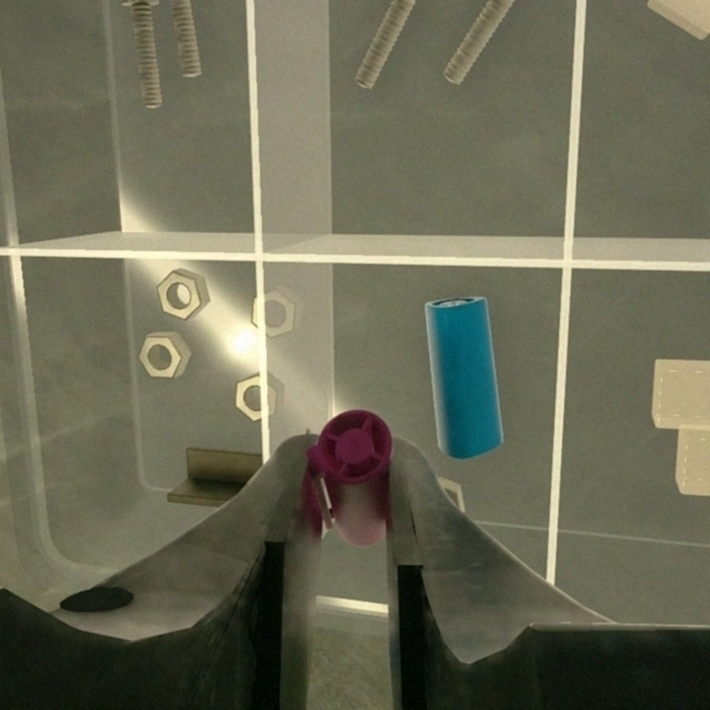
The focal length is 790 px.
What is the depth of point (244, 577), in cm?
8.0
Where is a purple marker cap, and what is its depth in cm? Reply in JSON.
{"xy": [345, 464], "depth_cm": 12.1}
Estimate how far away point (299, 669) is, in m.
0.109
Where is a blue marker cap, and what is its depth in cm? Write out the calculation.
Position in the image: (453, 393)
Endpoints: (454, 298), (472, 457)
Apparent size = √((472 - 454)² + (457 - 298)²) = 160 px
Actual size ≈ 3.1 cm
Depth = focal length × actual size / apparent size = 790 × 3.1 / 160 = 15.3 cm
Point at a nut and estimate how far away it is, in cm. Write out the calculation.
Position in the image: (197, 288)
Endpoints: (164, 312), (201, 275)
Apparent size = √((201 - 164)² + (312 - 275)²) = 52 px
Actual size ≈ 1.1 cm
Depth = focal length × actual size / apparent size = 790 × 1.1 / 52 = 16.7 cm
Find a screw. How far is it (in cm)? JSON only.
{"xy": [464, 57], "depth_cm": 14.5}
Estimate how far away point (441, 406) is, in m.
0.155
